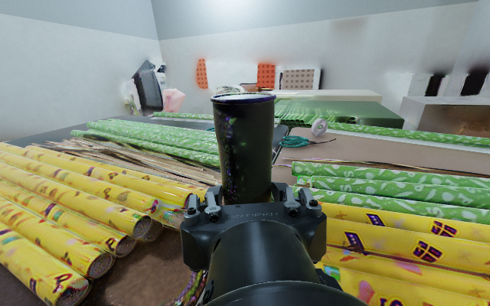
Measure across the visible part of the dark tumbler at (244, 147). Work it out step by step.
Real span ≈ 5.3 cm
Opposite edges: (218, 149), (272, 146)
Span in pixels = √((272 − 218)² + (149 − 146)²) = 54 px
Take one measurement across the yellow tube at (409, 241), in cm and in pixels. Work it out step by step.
Real span ≈ 3.0 cm
Opposite edges: (406, 260), (411, 231)
Span in pixels = √((411 − 406)² + (260 − 231)²) = 29 px
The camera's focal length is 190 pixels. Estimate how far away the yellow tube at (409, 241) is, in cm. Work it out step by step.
Depth = focal length × real span ÷ span in pixels = 190 × 3.0 ÷ 29 = 19.7 cm
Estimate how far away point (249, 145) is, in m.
0.164
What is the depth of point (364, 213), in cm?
22.9
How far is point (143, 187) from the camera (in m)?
0.302
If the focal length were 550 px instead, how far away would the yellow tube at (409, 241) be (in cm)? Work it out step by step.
Depth = focal length × real span ÷ span in pixels = 550 × 3.0 ÷ 29 = 56.9 cm
